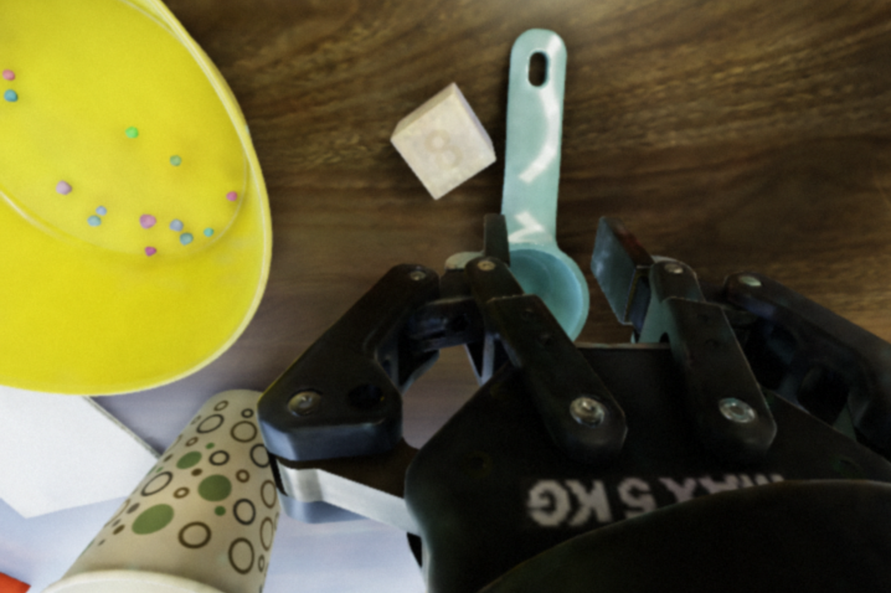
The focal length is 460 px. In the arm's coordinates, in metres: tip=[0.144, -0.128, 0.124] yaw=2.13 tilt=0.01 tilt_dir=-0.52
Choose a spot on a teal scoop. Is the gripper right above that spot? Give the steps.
Teal scoop: pixel (537, 119)
Where the gripper would land: (535, 205)
Error right in the picture ≈ 0.000 m
Error up in the picture ≈ 0.033 m
Picture right, in the arm's axes = (cos(yaw), sin(yaw)) = (cos(2.13), sin(2.13)) = (-0.531, 0.848)
Picture up, in the arm's axes = (-sin(yaw), cos(yaw)) = (-0.848, -0.531)
Move = error right × picture right + error up × picture up = 0.000 × (-0.531, 0.848) + 0.033 × (-0.848, -0.531) = (-0.028, -0.018) m
Goal = tip + move = (0.144, -0.128) + (-0.028, -0.018) = (0.116, -0.146) m
Length of the move = √((-0.028)² + (-0.018)²) = 0.033 m
Lined up (within 0.02 m)? 0.033 ≥ 0.02, so no
